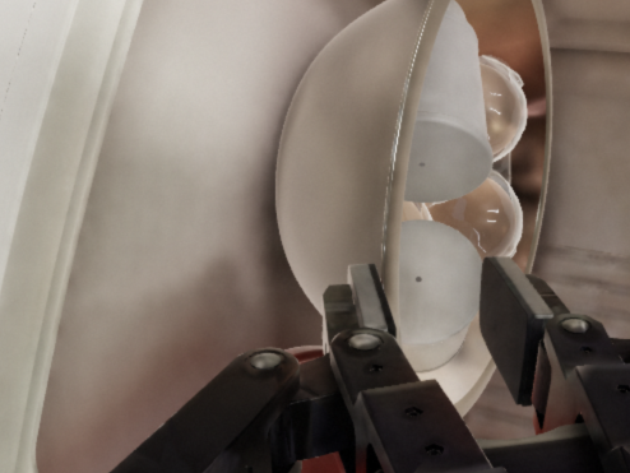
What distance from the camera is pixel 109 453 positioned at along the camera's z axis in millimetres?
201

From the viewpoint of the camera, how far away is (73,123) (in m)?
0.12

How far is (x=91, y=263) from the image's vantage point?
18.3cm

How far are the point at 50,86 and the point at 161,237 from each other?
0.09 meters

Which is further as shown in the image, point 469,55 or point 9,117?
point 469,55

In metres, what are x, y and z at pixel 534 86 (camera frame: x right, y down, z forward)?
(0.108, -0.071, 0.309)

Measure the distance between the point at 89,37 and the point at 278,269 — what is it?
15.3cm

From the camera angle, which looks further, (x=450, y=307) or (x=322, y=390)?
(x=450, y=307)

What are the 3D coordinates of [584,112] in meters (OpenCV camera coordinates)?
(0.152, -0.067, 0.351)

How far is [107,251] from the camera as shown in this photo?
0.19m

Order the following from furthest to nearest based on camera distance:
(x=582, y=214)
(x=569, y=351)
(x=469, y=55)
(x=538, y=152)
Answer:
1. (x=582, y=214)
2. (x=538, y=152)
3. (x=469, y=55)
4. (x=569, y=351)

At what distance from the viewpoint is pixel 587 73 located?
0.35m

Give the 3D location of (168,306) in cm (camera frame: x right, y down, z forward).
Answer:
(-4.7, 2.3, 21.4)

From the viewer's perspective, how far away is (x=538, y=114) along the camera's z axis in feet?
1.04

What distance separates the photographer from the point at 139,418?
21.1 cm

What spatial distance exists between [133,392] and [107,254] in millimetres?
49

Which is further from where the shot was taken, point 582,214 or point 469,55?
point 582,214

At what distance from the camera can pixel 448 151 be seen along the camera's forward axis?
0.20 metres

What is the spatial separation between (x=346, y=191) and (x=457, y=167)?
3.6 centimetres

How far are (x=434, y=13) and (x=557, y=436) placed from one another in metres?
0.12

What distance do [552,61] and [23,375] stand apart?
12.91 inches

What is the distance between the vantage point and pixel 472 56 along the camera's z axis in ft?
0.69

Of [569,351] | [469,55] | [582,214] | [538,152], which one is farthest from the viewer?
[582,214]
